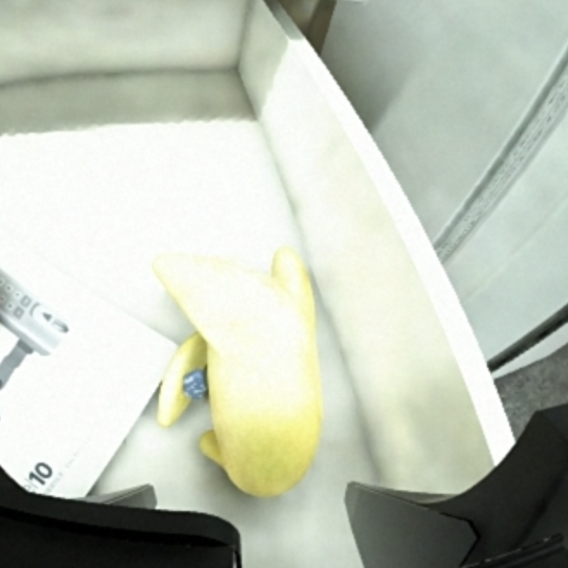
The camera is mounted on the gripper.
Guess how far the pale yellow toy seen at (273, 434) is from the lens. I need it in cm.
15.3 centimeters.
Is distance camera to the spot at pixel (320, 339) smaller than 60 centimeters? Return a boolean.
true
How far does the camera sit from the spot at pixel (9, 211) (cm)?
About 23.1 centimeters from the camera.
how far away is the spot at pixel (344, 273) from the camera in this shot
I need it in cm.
The spot at pixel (344, 273) sits about 22.2 centimeters away.
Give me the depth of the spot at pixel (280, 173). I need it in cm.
Approximately 29.7 centimeters.
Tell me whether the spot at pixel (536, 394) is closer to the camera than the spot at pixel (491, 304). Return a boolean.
false
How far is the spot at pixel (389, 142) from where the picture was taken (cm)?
Somewhere near 35.5 centimeters.
